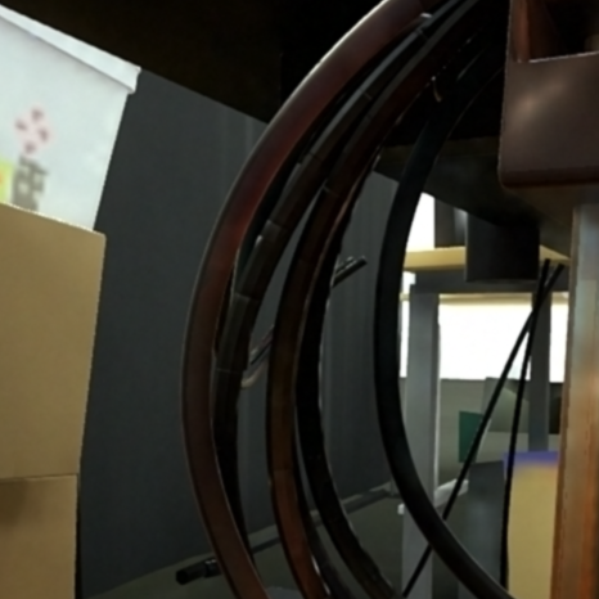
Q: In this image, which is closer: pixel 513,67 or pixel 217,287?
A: pixel 513,67
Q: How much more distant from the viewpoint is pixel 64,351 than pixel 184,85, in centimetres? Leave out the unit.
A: 82.1
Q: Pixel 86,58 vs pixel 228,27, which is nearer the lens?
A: pixel 228,27
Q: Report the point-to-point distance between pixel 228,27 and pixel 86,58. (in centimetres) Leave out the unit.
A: 102.4
